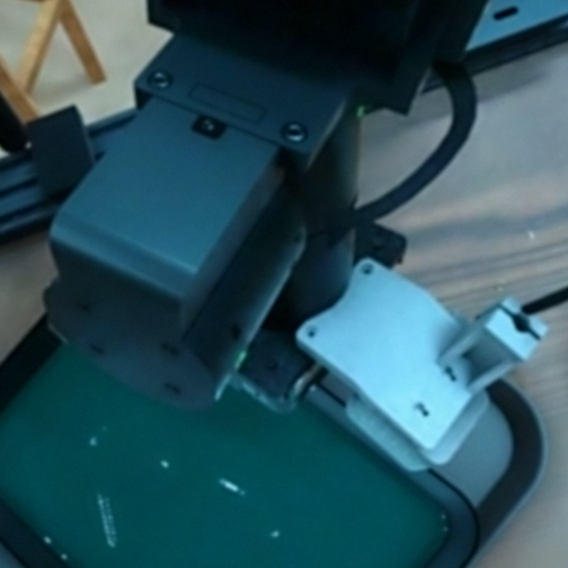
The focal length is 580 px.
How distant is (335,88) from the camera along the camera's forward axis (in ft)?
0.53

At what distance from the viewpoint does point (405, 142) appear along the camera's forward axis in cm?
44.8

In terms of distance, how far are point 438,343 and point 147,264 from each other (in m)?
0.16

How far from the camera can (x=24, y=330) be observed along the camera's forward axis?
408 mm

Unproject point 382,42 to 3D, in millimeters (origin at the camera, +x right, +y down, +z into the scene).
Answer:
(21, -55, 151)

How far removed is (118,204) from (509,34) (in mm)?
367

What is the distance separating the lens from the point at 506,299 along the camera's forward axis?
0.781 ft

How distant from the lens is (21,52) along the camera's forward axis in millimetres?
1386

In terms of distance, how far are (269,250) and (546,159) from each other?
13.26 inches

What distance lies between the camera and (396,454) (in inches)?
9.90

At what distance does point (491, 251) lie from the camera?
1.390 ft

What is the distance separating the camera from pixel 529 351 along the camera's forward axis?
232 millimetres

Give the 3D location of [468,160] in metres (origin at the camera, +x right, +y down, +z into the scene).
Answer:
(0.121, -0.081, 0.443)

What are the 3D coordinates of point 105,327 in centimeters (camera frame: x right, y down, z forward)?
(-4.9, 1.2, 15.2)

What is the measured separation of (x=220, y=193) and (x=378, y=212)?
0.05 meters

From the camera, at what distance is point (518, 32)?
1.396ft
